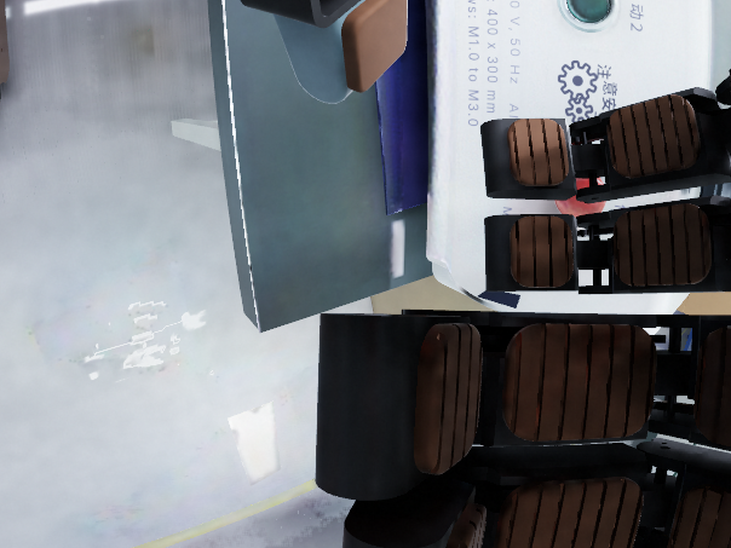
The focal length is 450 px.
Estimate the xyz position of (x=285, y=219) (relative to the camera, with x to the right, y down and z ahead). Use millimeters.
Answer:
(-37, -26, 208)

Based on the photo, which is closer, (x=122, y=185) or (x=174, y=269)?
(x=122, y=185)

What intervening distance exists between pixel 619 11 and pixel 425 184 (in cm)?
13.9

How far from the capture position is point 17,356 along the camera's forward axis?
0.733 m

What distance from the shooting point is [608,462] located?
0.063m

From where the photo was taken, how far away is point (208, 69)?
0.789m

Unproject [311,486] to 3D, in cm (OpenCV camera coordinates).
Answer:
(-17.5, 72.0, 140.6)

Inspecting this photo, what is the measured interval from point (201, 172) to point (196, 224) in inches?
4.33

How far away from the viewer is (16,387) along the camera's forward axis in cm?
74.7

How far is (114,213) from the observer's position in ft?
2.558

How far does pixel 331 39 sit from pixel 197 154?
2.819 feet

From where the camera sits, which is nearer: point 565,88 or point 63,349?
point 565,88

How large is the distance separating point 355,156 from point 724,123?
6.59 inches

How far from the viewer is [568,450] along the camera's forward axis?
2.83 inches

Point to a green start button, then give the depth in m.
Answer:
[582,3], 0.139 m

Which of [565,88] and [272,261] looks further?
[272,261]

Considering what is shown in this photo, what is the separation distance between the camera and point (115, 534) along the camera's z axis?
1.011 metres

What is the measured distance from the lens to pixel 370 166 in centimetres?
22.6
